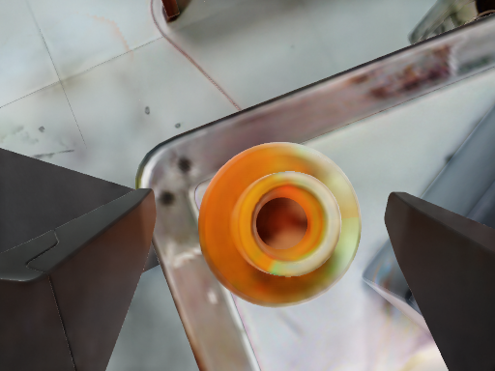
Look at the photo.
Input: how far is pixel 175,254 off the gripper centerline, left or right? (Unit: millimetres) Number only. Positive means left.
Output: 40
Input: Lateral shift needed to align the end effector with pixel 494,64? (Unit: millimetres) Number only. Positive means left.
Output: -114
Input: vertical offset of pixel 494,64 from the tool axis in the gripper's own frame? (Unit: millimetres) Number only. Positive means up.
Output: 29
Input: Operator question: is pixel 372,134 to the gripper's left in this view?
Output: nope
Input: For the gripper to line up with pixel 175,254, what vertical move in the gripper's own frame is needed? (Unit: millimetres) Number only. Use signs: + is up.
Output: -48
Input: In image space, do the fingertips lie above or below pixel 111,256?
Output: above
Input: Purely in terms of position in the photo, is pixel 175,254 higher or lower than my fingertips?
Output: lower
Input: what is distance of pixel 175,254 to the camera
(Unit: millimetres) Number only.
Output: 168
